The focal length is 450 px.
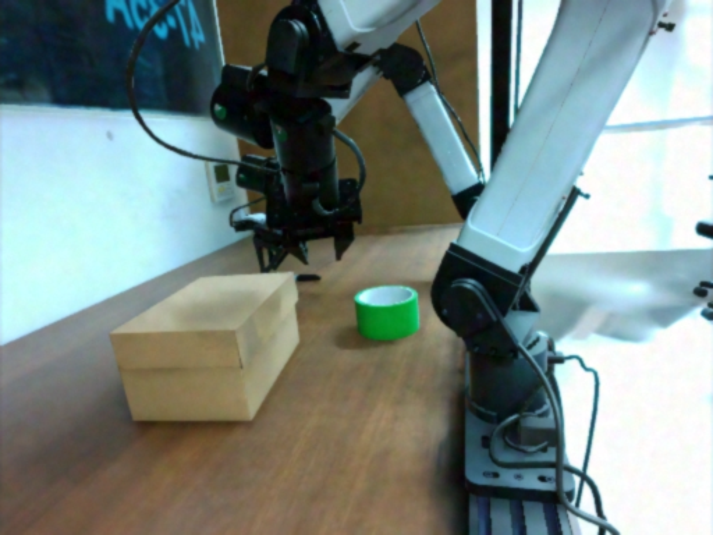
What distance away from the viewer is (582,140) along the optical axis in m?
0.284

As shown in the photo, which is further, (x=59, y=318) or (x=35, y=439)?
(x=59, y=318)

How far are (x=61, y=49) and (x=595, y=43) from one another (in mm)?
1040

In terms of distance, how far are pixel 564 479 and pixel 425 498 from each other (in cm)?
9.9

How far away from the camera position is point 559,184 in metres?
0.298

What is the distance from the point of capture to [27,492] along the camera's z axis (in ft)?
1.249

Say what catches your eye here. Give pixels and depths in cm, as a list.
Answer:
- green tape roll (380, 309): 59.9 cm
- brown cardboard box (180, 360): 44.1 cm

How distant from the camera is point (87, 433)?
0.458 m

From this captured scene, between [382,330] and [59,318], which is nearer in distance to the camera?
[382,330]

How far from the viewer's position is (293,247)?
48.7 centimetres

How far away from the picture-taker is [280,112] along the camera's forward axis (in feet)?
1.321

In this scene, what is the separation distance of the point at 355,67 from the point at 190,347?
305 millimetres

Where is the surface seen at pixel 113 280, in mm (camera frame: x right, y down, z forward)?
(-519, 28, 957)

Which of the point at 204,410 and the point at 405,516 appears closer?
the point at 405,516

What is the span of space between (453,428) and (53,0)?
1095 millimetres

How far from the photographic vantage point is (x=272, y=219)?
467 millimetres

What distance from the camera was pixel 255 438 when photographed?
0.425 meters

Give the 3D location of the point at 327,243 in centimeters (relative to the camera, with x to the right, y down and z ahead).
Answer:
(-8.2, -7.0, 129.0)
